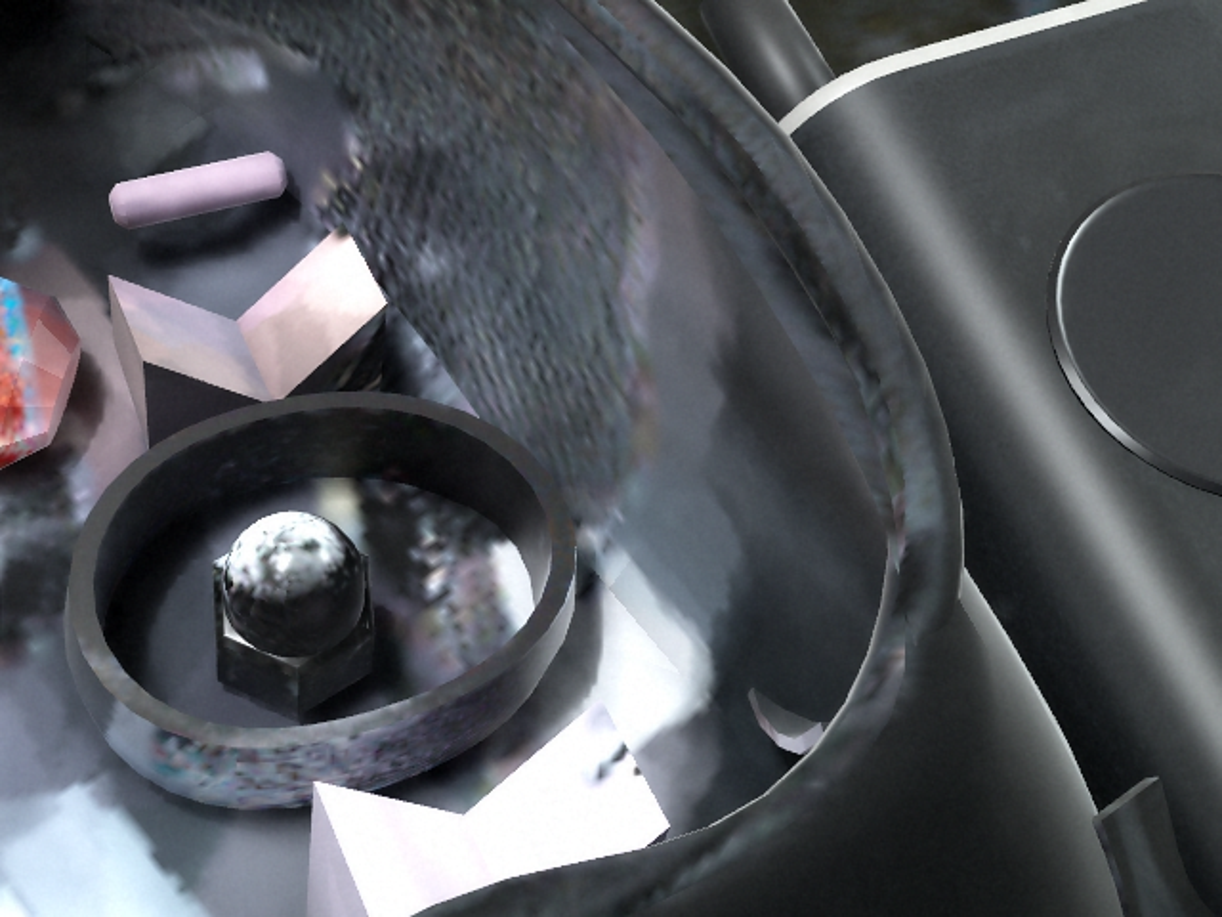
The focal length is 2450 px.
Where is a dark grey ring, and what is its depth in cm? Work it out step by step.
Position in the image: (426, 459)
Opposite edges: (67, 656), (574, 534)
Span in the image = √((574 − 67)² + (656 − 534)²) = 521 px
True span ≈ 5.9 cm
Depth = focal length × true span ÷ span in the image = 2450 × 5.9 ÷ 521 = 27.7 cm
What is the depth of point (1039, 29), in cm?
32.2
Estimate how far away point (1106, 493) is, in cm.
28.7
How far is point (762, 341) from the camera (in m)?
0.24
